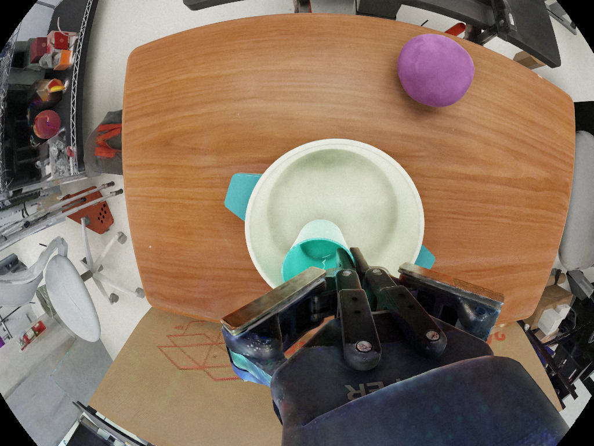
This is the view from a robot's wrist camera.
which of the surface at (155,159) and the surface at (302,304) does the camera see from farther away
the surface at (155,159)
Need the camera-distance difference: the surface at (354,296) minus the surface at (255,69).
roughly -8.7 cm
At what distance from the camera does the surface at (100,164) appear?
roughly 82.8 cm
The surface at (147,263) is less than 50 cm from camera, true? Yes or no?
yes
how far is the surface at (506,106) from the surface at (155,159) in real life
roughly 37.9 cm
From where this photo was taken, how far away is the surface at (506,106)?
roughly 15.6 cm
